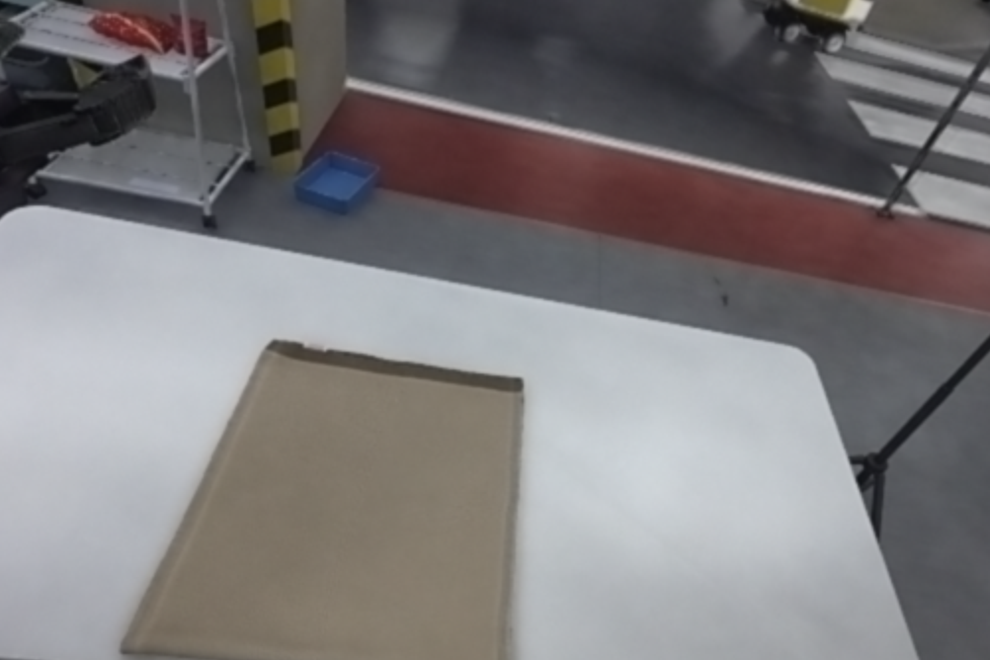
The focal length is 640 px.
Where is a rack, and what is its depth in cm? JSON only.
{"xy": [168, 176], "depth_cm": 216.9}
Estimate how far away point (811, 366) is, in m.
1.035
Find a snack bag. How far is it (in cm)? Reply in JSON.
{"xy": [117, 28], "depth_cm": 190.5}
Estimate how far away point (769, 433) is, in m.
0.911
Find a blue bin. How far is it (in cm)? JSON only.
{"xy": [344, 204], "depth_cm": 232.4}
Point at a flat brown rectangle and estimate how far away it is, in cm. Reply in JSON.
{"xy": [293, 564], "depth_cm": 63.0}
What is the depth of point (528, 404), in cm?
84.9
